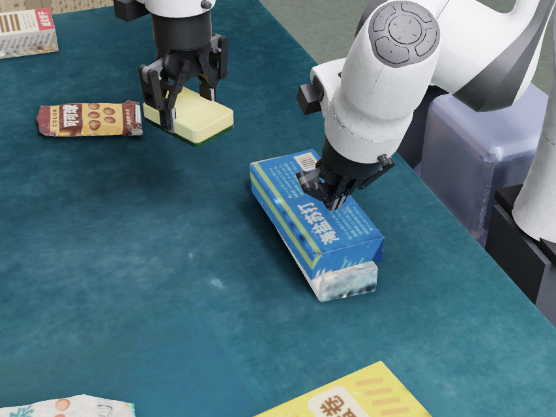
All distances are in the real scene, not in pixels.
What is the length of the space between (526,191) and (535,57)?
1.168 ft

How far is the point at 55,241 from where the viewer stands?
3.950 ft

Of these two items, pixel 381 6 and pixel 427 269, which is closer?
pixel 381 6

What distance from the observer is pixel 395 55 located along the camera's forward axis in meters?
0.82

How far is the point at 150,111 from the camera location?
1.18 meters

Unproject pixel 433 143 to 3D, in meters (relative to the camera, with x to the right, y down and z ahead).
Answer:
(0.266, -0.112, 1.494)

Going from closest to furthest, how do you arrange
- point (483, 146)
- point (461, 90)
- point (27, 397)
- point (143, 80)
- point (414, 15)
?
point (414, 15)
point (461, 90)
point (27, 397)
point (143, 80)
point (483, 146)

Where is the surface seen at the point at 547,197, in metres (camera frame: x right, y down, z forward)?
(0.361, -0.014, 1.175)

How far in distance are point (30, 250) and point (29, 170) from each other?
0.20m

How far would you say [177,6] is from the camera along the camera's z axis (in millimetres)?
1048

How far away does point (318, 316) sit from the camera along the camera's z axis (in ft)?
3.58

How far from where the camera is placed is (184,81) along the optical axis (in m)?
1.13

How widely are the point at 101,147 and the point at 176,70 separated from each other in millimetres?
326

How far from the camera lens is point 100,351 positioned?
103.8 cm

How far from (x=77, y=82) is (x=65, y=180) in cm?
30.9

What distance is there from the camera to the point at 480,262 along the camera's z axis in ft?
3.86

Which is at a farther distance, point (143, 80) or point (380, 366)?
point (143, 80)
